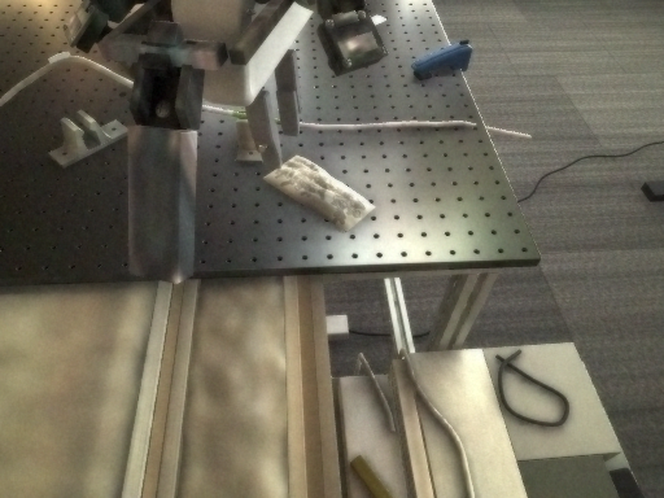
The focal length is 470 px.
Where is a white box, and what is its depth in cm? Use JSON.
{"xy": [464, 371], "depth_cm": 71.9}
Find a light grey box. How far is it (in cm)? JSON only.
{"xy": [568, 379], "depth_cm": 71.6}
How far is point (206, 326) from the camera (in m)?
0.446
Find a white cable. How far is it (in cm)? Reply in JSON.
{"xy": [53, 61], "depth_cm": 51.6}
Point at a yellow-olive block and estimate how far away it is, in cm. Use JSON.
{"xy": [371, 485], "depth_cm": 61.6}
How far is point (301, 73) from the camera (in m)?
0.694
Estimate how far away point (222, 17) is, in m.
0.283
